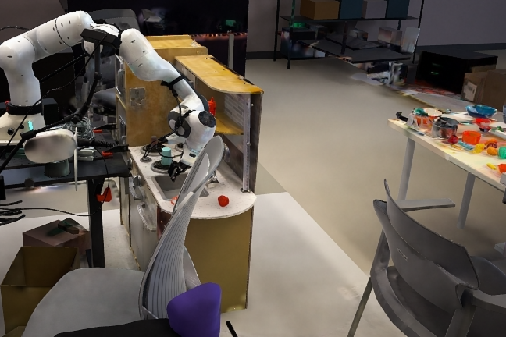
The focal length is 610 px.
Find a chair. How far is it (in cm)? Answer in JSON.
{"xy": [419, 305], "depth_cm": 198.9}
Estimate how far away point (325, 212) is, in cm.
351.6
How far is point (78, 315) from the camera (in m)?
1.83
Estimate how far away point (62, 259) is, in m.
2.46
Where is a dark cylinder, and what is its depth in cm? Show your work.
Pixel: (62, 169)
Endpoints: (43, 171), (69, 167)
Size in pixels = √((69 - 43)² + (171 - 167)²) = 26 px
Actual size ≈ 9.2 cm
Distance = focal length · actual size / size in pixels = 610 · 9.2 / 26 = 215.8 cm
